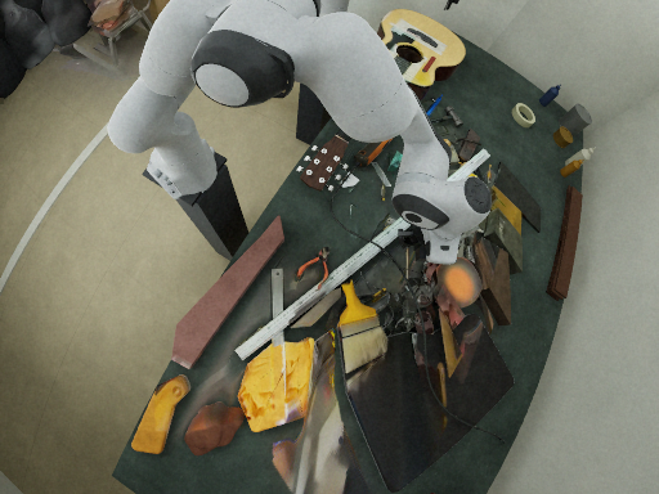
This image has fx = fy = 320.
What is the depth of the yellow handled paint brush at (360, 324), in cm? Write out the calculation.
Physical size: about 9.4 cm
Edge pixels: (340, 327), (379, 322)
Apparent size = sqrt((379 - 340)^2 + (327 - 322)^2) = 39 px
Depth = focal length * physical size / apparent size = 320 * 9.4 / 39 = 77.1 cm
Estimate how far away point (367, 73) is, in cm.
31.6
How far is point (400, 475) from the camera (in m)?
0.66
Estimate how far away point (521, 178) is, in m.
1.01
